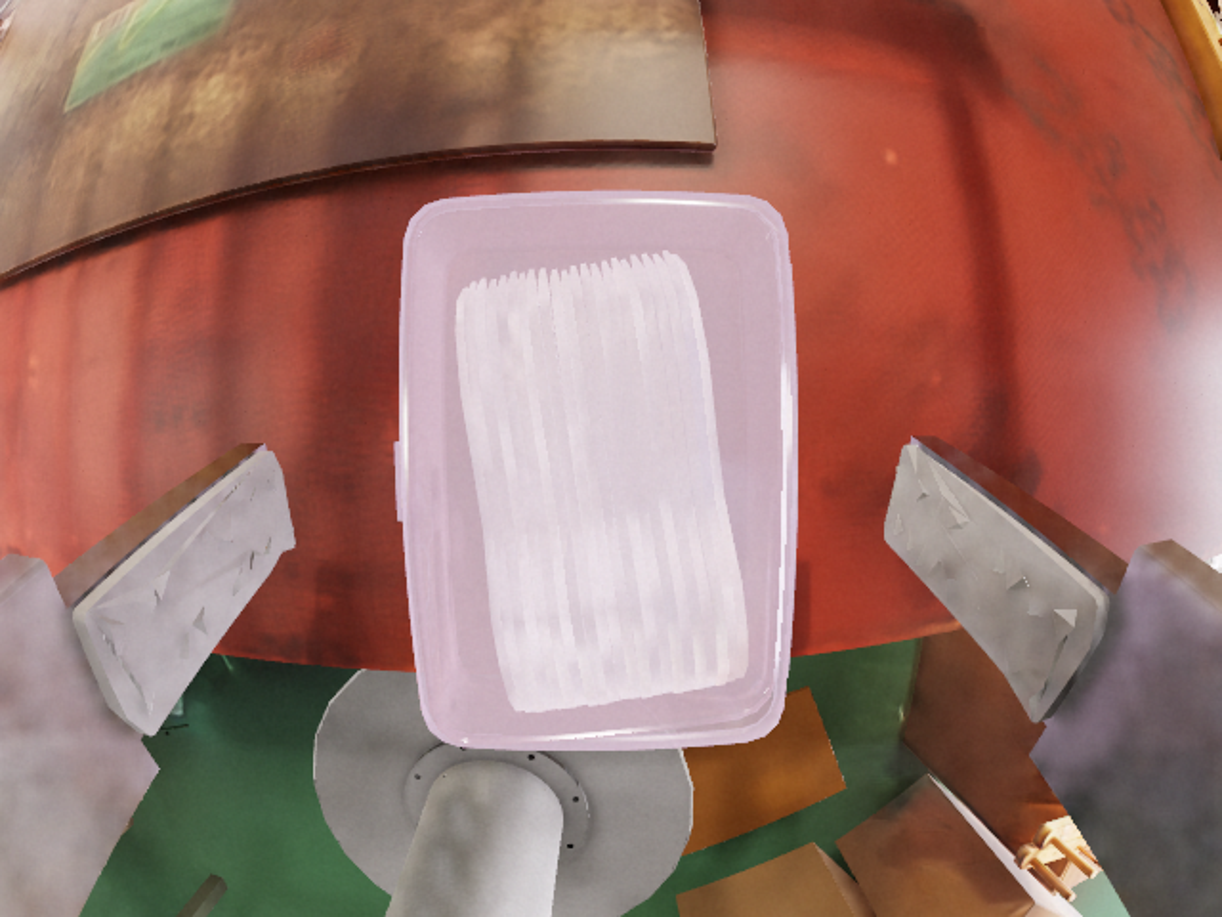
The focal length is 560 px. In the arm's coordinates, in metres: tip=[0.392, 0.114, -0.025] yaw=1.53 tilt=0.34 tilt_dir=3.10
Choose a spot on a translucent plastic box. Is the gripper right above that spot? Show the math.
Translucent plastic box: at (522, 432)
Where the gripper would land: (588, 493)
Error right in the picture ≈ -0.009 m
Error up in the picture ≈ 0.009 m
Picture right, in the arm's axes = (cos(yaw), sin(yaw)) = (cos(1.53), sin(1.53)) = (0.041, 0.999)
Picture up, in the arm's axes = (-sin(yaw), cos(yaw)) = (-0.999, 0.041)
Move = error right · picture right + error up · picture up = -0.009 · (0.041, 0.999) + 0.009 · (-0.999, 0.041) = (-0.009, -0.009) m
Target = tip + move = (0.392, 0.114) + (-0.009, -0.009) = (0.383, 0.105) m
Distance to move = √((-0.009)² + (-0.009)²) = 0.013 m
Lined up (within 0.02 m)? 0.013 < 0.02, so yes
